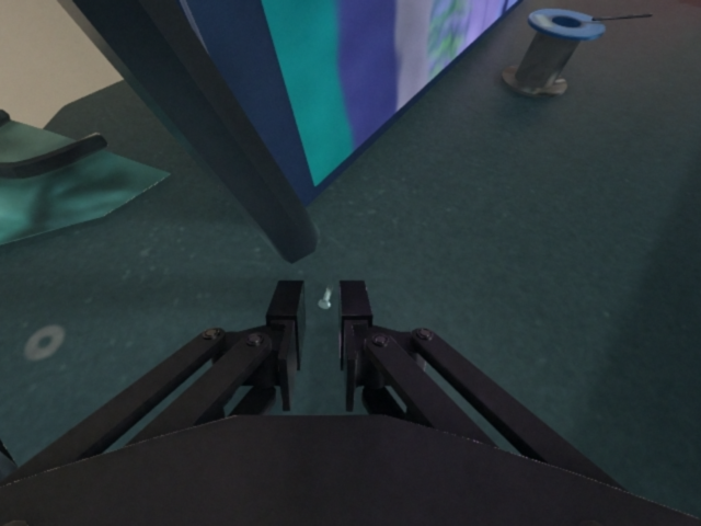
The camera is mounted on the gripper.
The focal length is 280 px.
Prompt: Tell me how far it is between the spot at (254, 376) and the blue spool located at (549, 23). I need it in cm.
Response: approx 26.0 centimetres

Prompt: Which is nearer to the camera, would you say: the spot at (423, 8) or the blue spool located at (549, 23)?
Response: the spot at (423, 8)

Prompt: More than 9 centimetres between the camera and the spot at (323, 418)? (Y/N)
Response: N

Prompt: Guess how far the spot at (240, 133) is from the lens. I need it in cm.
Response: 5.9 centimetres or so.

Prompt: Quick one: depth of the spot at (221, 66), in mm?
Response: That's 84 millimetres.

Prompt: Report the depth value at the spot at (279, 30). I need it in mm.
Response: The camera is 95 millimetres from the spot at (279, 30).

